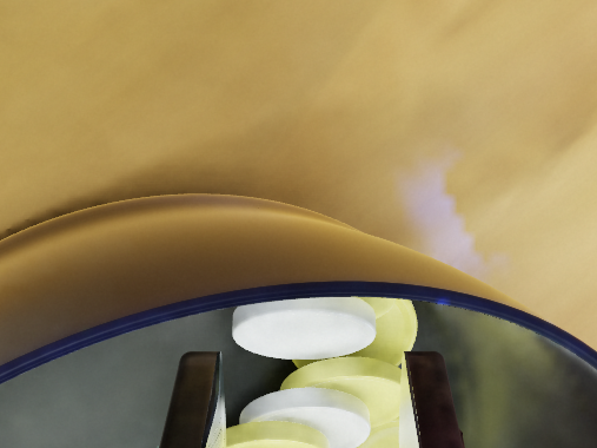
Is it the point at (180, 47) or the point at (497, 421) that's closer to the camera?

point at (180, 47)

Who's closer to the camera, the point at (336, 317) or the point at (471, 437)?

point at (336, 317)

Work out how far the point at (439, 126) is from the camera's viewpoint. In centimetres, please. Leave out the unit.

21.0

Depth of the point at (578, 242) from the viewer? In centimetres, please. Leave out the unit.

23.7

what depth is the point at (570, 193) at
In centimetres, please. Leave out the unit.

22.9

